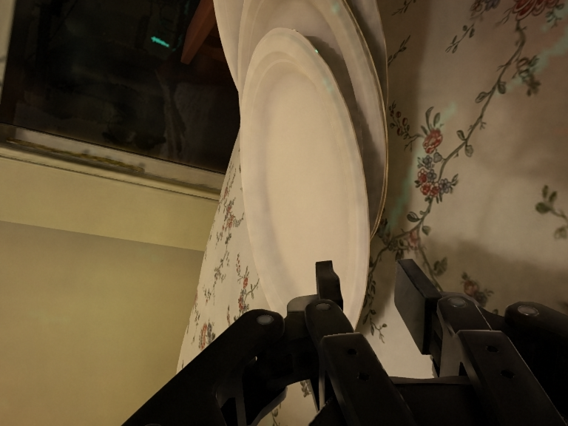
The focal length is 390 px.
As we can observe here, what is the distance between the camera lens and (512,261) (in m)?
0.192

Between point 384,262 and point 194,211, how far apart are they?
0.620m

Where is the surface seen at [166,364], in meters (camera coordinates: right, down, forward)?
(-0.269, 0.349, 0.904)

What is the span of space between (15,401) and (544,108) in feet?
3.329

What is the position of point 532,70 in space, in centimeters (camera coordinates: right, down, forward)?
(12.1, -7.0, 19.2)

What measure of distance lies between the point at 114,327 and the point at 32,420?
252mm

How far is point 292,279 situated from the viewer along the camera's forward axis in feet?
1.215

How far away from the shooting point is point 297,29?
30.8 cm

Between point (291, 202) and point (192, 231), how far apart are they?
1.751 ft

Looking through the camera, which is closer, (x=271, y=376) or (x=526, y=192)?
(x=271, y=376)

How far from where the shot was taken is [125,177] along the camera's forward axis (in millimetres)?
789

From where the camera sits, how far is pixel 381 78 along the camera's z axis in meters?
0.244

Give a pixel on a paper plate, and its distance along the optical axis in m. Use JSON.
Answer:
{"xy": [371, 61], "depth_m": 0.218}

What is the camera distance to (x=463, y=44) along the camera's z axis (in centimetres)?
24.0

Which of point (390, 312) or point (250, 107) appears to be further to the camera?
point (250, 107)

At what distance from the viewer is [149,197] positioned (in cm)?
79.8

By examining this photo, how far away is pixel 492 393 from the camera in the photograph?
7.9 centimetres

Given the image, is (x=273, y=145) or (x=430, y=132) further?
(x=273, y=145)
